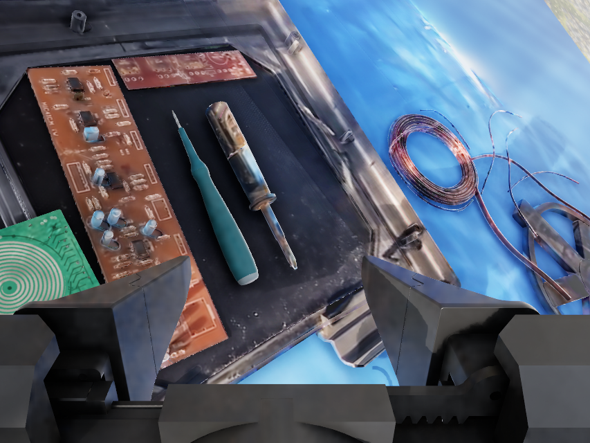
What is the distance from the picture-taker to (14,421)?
0.320 ft

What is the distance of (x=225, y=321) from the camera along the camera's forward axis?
0.276 metres

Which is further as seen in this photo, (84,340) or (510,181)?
(510,181)

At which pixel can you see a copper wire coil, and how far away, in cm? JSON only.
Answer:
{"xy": [405, 168], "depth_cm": 42.2}

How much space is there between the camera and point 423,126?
1.496 feet

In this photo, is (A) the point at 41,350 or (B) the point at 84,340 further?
(B) the point at 84,340

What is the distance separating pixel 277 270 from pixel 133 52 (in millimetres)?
183

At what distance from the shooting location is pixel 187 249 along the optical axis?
280 millimetres

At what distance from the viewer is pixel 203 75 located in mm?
344

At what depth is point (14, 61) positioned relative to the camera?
27.2 centimetres

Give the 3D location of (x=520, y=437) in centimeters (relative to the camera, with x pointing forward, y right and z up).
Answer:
(10.5, 5.0, -4.8)

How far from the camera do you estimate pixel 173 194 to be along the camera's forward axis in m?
0.293

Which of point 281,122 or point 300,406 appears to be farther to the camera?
point 281,122

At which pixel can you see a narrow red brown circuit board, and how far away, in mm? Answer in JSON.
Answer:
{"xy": [149, 68], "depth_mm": 321}

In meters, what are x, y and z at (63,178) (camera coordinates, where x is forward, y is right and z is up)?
(0.261, -0.134, 0.025)

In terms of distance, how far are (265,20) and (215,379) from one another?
0.307 metres

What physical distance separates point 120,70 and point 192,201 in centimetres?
10.3

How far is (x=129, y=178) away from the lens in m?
0.280

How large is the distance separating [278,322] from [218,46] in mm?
222
